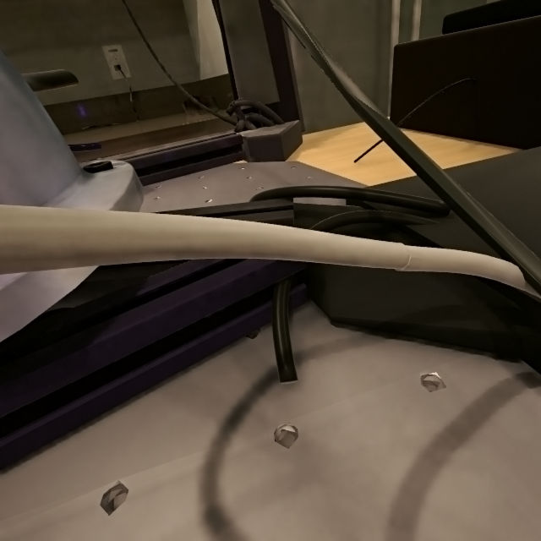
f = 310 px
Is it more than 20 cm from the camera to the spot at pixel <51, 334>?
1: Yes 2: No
2
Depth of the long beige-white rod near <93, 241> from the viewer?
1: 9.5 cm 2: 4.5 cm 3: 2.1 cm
3
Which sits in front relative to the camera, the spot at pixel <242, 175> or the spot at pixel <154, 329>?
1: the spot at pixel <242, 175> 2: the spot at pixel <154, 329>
2
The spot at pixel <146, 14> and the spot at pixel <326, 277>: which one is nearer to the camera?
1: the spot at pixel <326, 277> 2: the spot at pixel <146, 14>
1
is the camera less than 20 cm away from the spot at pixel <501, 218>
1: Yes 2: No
1
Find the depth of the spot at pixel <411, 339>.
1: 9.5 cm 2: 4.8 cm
1
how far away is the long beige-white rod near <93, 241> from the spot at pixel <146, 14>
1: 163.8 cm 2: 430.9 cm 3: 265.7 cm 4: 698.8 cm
1
